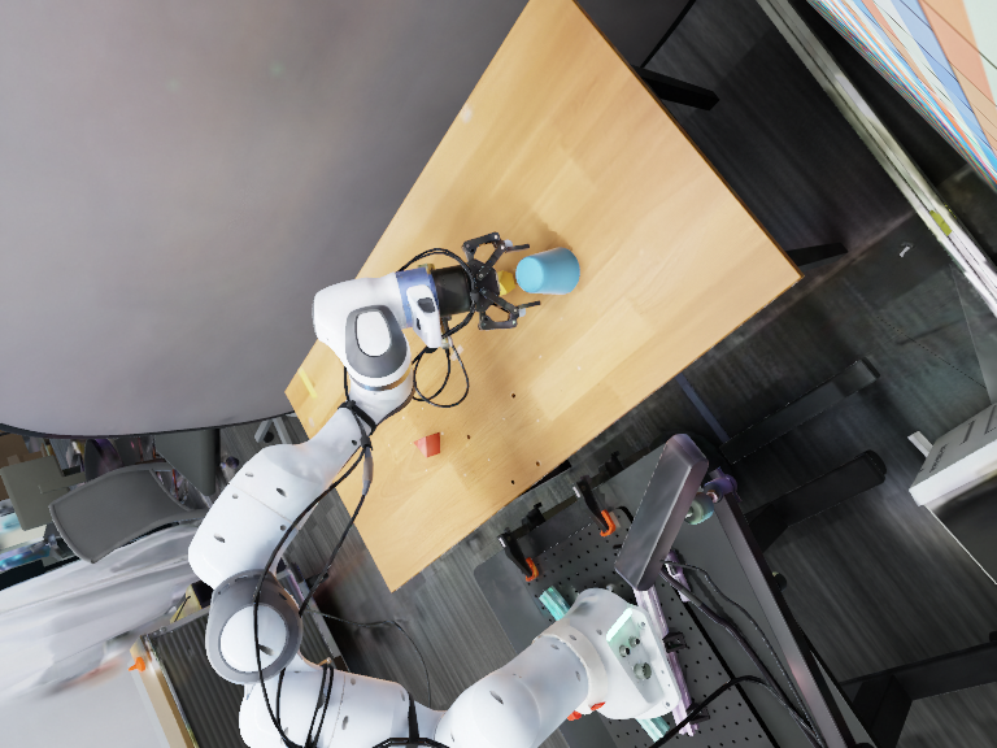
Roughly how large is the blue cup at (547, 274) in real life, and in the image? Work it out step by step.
True span ≈ 10.4 cm
Edge pixels: (518, 283), (578, 265)
Span in pixels = √((578 − 518)² + (283 − 265)²) = 63 px
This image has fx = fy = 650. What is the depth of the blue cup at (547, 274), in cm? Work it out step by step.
Distance from the camera = focal length × true span ÷ span in pixels = 650 × 10.4 ÷ 63 = 107.3 cm
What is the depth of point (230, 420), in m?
2.215
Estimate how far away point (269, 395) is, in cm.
220.4
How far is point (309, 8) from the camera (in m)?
1.057
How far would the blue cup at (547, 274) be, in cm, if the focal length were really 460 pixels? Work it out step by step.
Distance from the camera = focal length × true span ÷ span in pixels = 460 × 10.4 ÷ 63 = 75.9 cm
